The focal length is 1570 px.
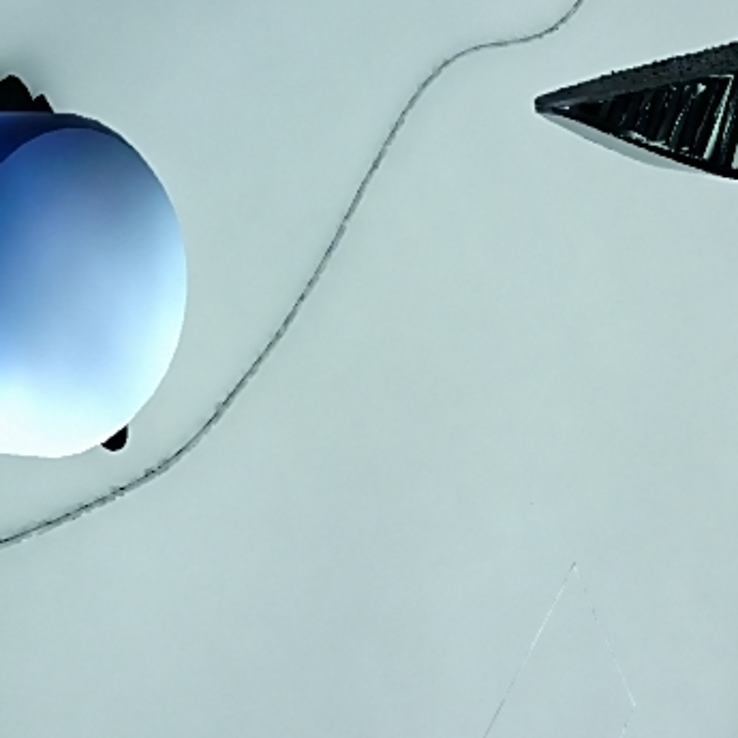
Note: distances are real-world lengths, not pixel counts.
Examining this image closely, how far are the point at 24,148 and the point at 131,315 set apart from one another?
20 millimetres

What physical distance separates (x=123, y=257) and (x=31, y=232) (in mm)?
12

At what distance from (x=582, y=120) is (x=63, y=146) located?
0.674 feet

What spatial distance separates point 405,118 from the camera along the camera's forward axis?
50.4 cm

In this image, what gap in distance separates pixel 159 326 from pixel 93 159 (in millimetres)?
18

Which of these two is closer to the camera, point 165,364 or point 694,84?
point 165,364

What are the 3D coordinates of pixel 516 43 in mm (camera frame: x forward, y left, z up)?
(557, -53, 117)

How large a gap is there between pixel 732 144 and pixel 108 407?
230 mm

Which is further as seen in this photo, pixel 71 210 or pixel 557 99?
pixel 557 99

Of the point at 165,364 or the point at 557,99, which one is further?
the point at 557,99

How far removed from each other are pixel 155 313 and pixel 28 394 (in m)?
0.02

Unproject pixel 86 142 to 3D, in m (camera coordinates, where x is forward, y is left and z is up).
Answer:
(0.144, 0.026, 0.021)

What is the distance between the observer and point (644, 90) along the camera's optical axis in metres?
0.33

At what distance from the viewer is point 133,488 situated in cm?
41.4

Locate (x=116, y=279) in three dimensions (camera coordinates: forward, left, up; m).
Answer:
(0.149, 0.024, 0.009)

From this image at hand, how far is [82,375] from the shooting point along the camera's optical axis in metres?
0.15

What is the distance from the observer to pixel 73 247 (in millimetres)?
144

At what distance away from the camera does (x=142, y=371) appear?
0.15 m

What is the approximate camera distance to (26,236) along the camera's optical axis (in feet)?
0.46

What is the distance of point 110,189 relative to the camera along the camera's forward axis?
0.15 m

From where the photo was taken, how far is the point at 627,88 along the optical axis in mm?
332
